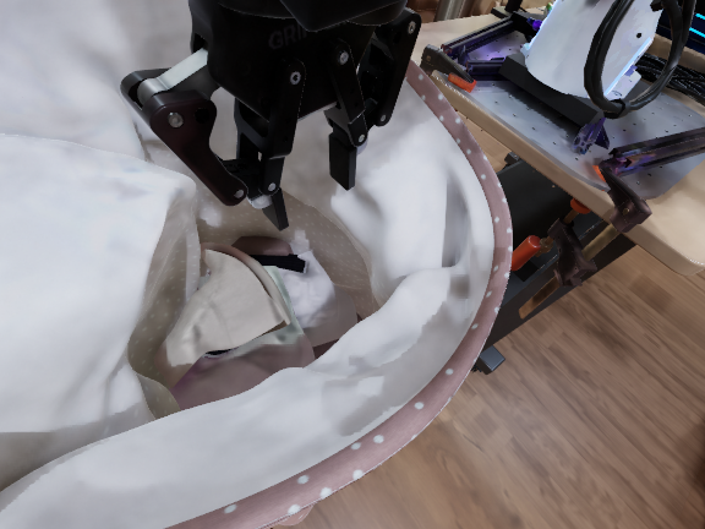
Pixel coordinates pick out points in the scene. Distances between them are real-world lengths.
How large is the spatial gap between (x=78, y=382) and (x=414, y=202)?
0.836 feet

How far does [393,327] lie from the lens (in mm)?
246

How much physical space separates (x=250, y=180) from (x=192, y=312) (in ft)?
0.961

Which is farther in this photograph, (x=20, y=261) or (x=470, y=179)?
(x=470, y=179)

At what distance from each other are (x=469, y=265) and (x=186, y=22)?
313 millimetres

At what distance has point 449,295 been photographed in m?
0.236

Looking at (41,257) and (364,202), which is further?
(364,202)

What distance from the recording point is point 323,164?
1.158ft

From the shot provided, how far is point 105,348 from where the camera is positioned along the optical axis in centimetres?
19.5

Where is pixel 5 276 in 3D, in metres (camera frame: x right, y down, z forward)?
(-0.171, 0.006, 0.163)

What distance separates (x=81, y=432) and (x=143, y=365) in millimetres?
232

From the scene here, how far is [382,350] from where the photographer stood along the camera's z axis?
9.68 inches

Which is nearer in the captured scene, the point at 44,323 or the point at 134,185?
the point at 44,323

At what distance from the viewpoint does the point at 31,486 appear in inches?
5.83

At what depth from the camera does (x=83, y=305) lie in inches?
6.89

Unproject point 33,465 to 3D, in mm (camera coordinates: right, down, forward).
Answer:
(-169, 107, 175)

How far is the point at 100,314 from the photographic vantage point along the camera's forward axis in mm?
180

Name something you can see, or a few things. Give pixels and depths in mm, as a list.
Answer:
- black strip (296,262): 516 mm
- white crumpled cloth (307,296): 471 mm
